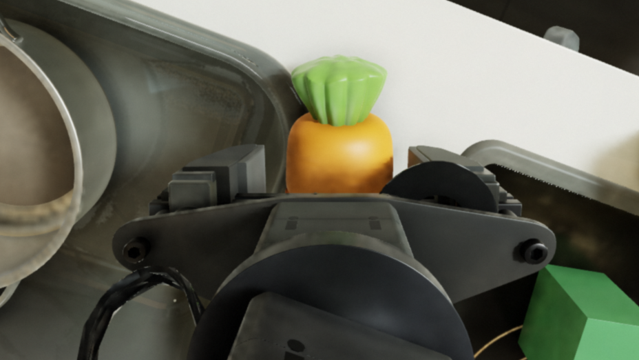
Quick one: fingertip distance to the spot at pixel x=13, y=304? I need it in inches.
Looks like 7.2in.
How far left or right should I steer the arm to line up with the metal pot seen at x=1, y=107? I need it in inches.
Roughly 6.6in left for the metal pot seen at x=1, y=107.
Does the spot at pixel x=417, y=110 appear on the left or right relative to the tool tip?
Looks like right.
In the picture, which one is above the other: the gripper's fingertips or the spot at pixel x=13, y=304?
In the picture, the gripper's fingertips are above the spot at pixel x=13, y=304.
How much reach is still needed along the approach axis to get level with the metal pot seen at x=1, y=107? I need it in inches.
2.8in from the fingertips.
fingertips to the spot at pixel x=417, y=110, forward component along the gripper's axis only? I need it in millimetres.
That'd be 14mm.
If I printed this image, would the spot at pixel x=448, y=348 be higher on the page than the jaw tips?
No.
